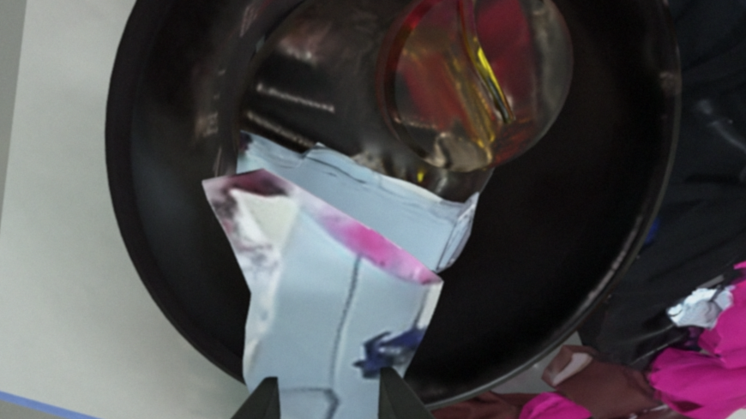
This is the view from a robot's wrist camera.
The along-axis distance from the fingertips to the pink fabric scraps at <677, 376> works out to 11.3 centimetres.
In the photo, the pink fabric scraps at <677, 376> is found to the right of the gripper.
